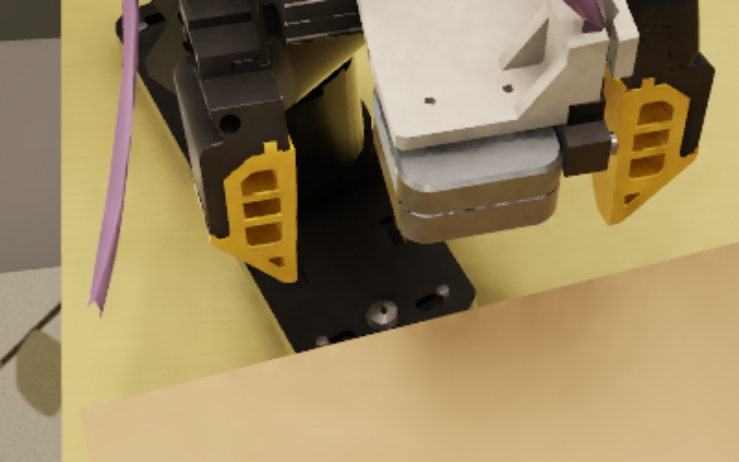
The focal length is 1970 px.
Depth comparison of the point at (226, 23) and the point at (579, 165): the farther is the point at (226, 23).
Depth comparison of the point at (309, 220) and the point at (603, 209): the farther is the point at (309, 220).
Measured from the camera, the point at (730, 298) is 57.5 cm away.
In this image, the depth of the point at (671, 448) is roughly 54.5 cm.
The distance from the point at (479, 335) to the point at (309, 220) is 17.5 cm.
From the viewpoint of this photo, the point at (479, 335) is 57.2 cm away.
